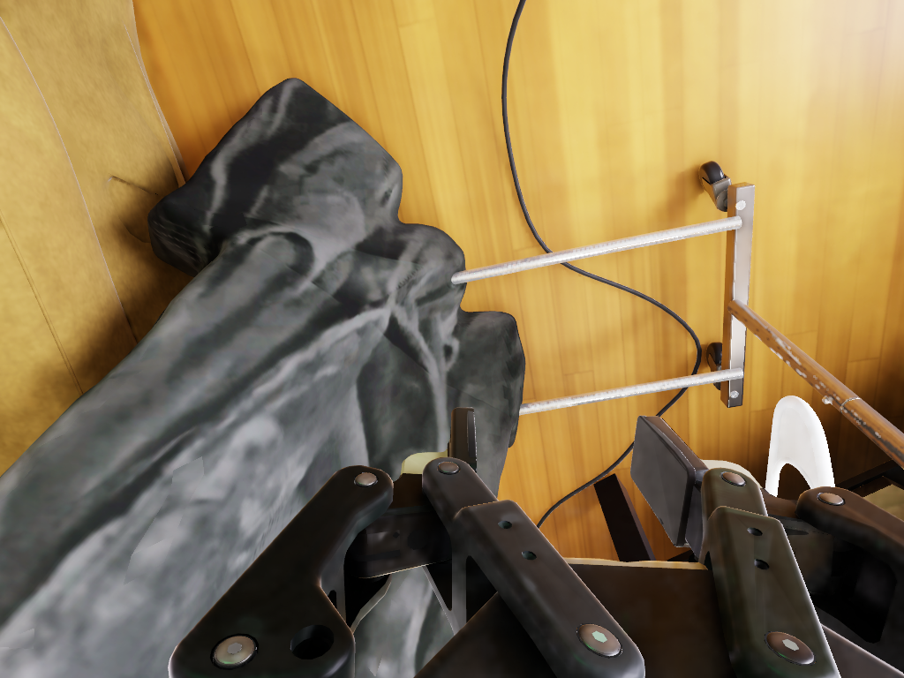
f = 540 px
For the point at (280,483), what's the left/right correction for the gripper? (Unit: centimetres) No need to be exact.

17 cm left or so.

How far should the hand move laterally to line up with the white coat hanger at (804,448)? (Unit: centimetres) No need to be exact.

It comes to 16 cm right.

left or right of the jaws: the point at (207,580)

My answer: left.

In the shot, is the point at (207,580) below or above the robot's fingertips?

In the shot, the point at (207,580) is below the robot's fingertips.

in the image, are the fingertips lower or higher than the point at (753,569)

In the image, the fingertips appear higher than the point at (753,569).

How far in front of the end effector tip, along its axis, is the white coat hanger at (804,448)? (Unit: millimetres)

106 mm forward.

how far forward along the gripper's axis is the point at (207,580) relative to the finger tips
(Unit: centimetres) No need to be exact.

14 cm.

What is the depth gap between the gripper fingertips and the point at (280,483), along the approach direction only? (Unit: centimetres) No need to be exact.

Approx. 23 cm.

